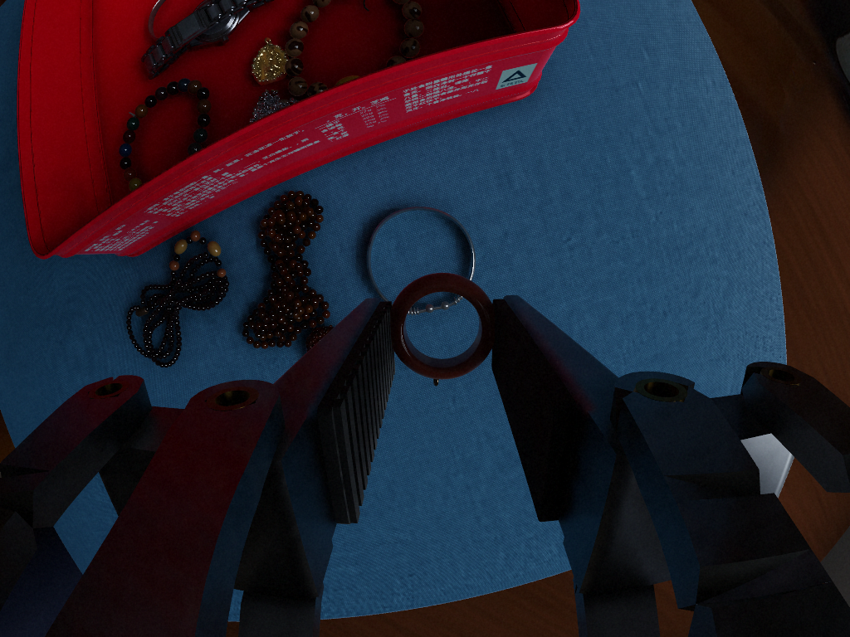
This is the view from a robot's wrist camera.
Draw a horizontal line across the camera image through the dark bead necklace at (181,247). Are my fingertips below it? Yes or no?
Yes.
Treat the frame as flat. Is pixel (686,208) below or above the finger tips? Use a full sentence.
In the frame, pixel (686,208) is above the finger tips.
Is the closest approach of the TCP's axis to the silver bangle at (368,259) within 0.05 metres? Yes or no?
yes
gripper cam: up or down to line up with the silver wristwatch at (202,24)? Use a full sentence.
In my own camera frame, to point at the silver wristwatch at (202,24) I have to go up.
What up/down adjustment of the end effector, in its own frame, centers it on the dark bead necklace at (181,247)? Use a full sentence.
The up/down move of the end effector in its own frame that lines it up with the dark bead necklace at (181,247) is 0.021 metres up.
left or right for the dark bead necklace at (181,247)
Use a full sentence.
Relative to the gripper, the dark bead necklace at (181,247) is on the left.
